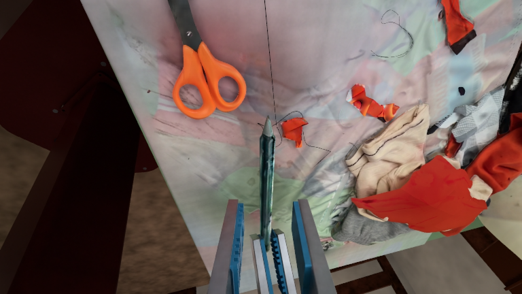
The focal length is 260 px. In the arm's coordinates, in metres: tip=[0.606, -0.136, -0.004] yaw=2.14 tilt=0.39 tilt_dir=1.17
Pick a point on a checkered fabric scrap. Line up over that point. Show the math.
Checkered fabric scrap: pixel (479, 133)
Spot straight below the gripper: (261, 194)
Offset right in the picture ≈ 0.345 m
Offset up in the picture ≈ -0.099 m (measured parallel to the ground, though from here the point appears above the landing spot)
Picture right, in the arm's axes = (cos(yaw), sin(yaw)) = (cos(2.14), sin(2.14)) = (-0.539, 0.842)
Picture up, in the arm's axes = (-sin(yaw), cos(yaw)) = (-0.842, -0.539)
Move = offset right × picture right + offset up × picture up = 0.345 × (-0.539, 0.842) + (-0.099) × (-0.842, -0.539) = (-0.103, 0.344) m
New position = tip + move = (0.606, -0.136) + (-0.103, 0.344) = (0.503, 0.208) m
Distance to move = √((-0.103)² + 0.344²) = 0.359 m
Already lined up (within 0.02 m)? 0.359 ≥ 0.02, so no
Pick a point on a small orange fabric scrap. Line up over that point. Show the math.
Small orange fabric scrap: pixel (289, 127)
Spot straight below the gripper: (261, 194)
Offset right in the picture ≈ 0.058 m
Offset up in the picture ≈ -0.038 m (measured parallel to the ground, though from here the point appears above the landing spot)
Picture right, in the arm's axes = (cos(yaw), sin(yaw)) = (cos(2.14), sin(2.14)) = (-0.539, 0.842)
Picture up, in the arm's axes = (-sin(yaw), cos(yaw)) = (-0.842, -0.539)
Move = offset right × picture right + offset up × picture up = 0.058 × (-0.539, 0.842) + (-0.038) × (-0.842, -0.539) = (0.001, 0.069) m
New position = tip + move = (0.606, -0.136) + (0.001, 0.069) = (0.607, -0.067) m
Distance to move = √(0.001² + 0.069²) = 0.069 m
Already lined up (within 0.02 m)? 0.069 ≥ 0.02, so no
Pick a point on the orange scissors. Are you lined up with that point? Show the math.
Orange scissors: pixel (194, 44)
Spot straight below the gripper: (261, 194)
Offset right in the picture ≈ -0.028 m
Offset up in the picture ≈ 0.060 m
Picture right, in the arm's axes = (cos(yaw), sin(yaw)) = (cos(2.14), sin(2.14)) = (-0.539, 0.842)
Picture up, in the arm's axes = (-sin(yaw), cos(yaw)) = (-0.842, -0.539)
Move = offset right × picture right + offset up × picture up = -0.028 × (-0.539, 0.842) + 0.060 × (-0.842, -0.539) = (-0.035, -0.056) m
New position = tip + move = (0.606, -0.136) + (-0.035, -0.056) = (0.571, -0.192) m
Distance to move = √((-0.035)² + (-0.056)²) = 0.066 m
Lined up (within 0.02 m)? 0.066 ≥ 0.02, so no
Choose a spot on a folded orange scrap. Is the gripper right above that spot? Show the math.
Folded orange scrap: pixel (387, 111)
Spot straight below the gripper: (261, 194)
Offset right in the picture ≈ 0.180 m
Offset up in the picture ≈ -0.040 m (measured parallel to the ground, though from here the point appears above the landing spot)
Picture right, in the arm's axes = (cos(yaw), sin(yaw)) = (cos(2.14), sin(2.14)) = (-0.539, 0.842)
Picture up, in the arm's axes = (-sin(yaw), cos(yaw)) = (-0.842, -0.539)
Move = offset right × picture right + offset up × picture up = 0.180 × (-0.539, 0.842) + (-0.040) × (-0.842, -0.539) = (-0.063, 0.173) m
New position = tip + move = (0.606, -0.136) + (-0.063, 0.173) = (0.543, 0.037) m
Distance to move = √((-0.063)² + 0.173²) = 0.184 m
Lined up (within 0.02 m)? 0.184 ≥ 0.02, so no
